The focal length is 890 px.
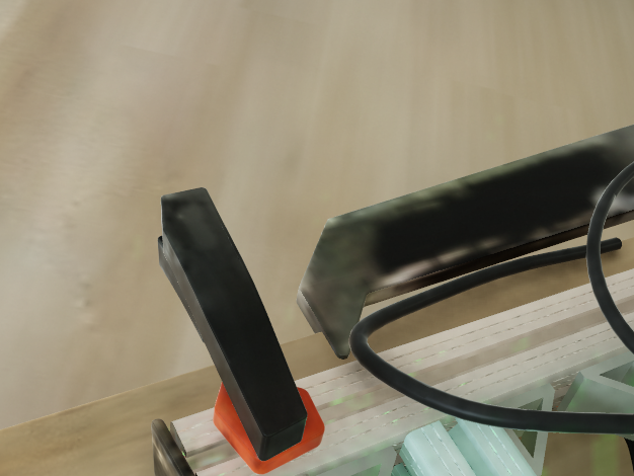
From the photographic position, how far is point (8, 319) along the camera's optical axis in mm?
1283

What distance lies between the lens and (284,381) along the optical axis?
294 mm

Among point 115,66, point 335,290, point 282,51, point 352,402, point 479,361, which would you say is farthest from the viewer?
point 282,51

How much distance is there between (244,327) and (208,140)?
4.400ft

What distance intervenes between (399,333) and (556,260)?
0.320 feet

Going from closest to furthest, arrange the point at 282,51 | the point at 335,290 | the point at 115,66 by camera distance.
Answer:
the point at 335,290
the point at 115,66
the point at 282,51

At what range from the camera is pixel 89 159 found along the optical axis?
5.049ft

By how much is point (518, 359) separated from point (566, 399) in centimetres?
3.9

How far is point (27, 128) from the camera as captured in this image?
157.1 centimetres

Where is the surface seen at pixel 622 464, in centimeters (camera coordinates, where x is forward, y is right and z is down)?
(37.5, 13.4, 10.0)

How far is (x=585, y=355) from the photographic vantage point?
36.6 cm

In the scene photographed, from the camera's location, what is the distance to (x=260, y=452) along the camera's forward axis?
0.286 metres

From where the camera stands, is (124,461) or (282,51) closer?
(124,461)

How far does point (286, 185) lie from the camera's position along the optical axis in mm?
1568

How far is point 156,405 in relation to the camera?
36.6cm

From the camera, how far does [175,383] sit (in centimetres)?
37.5

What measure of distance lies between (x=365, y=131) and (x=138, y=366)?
26.92 inches

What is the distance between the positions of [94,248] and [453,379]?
3.676ft

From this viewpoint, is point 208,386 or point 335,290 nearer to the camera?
point 208,386

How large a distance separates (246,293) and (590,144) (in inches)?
12.02

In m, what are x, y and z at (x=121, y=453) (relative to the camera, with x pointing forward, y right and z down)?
(0.349, -0.074, 0.082)

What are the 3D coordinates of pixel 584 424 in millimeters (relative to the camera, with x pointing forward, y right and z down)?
(290, 90, 63)

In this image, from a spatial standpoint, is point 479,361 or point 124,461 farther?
point 479,361
